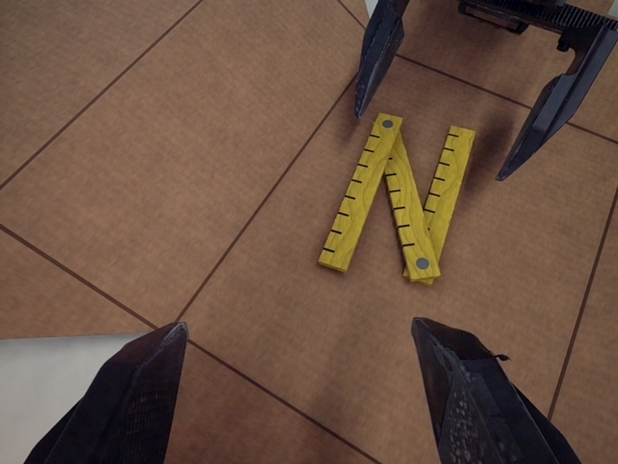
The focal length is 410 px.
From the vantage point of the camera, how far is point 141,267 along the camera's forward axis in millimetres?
212

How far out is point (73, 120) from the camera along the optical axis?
0.683 ft

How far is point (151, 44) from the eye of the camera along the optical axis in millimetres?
232

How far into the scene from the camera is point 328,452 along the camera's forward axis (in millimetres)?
186

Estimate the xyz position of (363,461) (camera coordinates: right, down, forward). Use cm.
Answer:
(2.5, 10.4, 18.7)

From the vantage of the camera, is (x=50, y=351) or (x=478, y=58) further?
(x=478, y=58)

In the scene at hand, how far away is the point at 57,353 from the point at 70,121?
0.120 metres

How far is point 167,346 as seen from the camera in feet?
0.305

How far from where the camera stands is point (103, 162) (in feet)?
0.693

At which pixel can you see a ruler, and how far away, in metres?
(429, 228), 0.235 metres

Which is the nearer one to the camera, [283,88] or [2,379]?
[2,379]

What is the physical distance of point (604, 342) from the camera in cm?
20.5

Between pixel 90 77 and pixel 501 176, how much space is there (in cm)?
22.2

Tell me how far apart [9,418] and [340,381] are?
0.162 meters

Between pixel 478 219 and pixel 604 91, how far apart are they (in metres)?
0.128

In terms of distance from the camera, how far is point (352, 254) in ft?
0.730

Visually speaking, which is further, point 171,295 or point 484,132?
point 484,132

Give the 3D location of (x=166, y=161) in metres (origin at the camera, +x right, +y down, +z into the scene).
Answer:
(-0.079, -0.039, 0.225)
